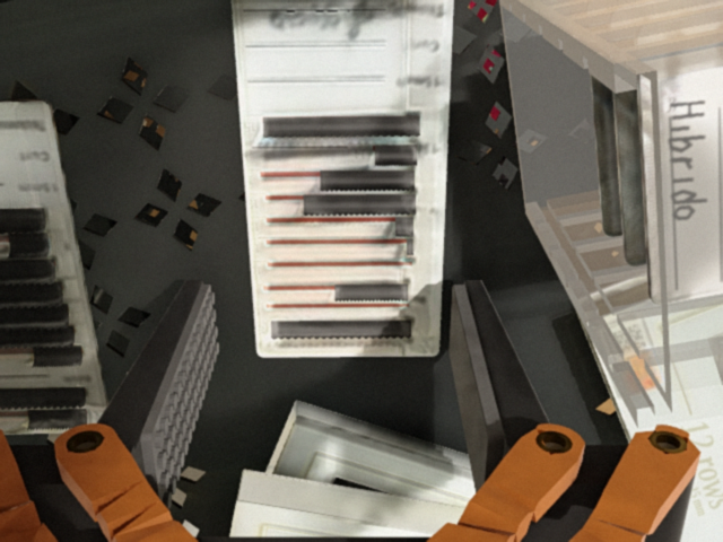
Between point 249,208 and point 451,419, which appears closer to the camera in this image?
point 249,208

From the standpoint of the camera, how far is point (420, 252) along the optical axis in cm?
21.1

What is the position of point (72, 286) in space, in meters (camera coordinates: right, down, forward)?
(-0.078, 0.004, 0.215)

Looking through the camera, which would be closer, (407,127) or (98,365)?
(407,127)

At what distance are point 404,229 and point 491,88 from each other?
0.041 metres

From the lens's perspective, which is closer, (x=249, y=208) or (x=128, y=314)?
(x=249, y=208)

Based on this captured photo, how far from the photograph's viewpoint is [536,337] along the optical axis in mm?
224

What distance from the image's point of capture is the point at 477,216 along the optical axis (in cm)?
20.9

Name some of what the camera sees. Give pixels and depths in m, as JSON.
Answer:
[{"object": "lash card", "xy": [306, 157], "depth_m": 0.200}]

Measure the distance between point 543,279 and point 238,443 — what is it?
10.2 cm

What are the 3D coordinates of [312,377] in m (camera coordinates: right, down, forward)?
(-0.014, 0.031, 0.230)

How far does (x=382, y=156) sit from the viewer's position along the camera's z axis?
0.654ft

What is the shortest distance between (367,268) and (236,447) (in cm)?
7.2

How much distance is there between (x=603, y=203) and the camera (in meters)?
0.174

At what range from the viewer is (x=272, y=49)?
0.189 metres

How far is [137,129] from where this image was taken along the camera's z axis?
0.199 metres

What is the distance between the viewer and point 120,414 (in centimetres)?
14.8

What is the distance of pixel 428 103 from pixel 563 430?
91 millimetres
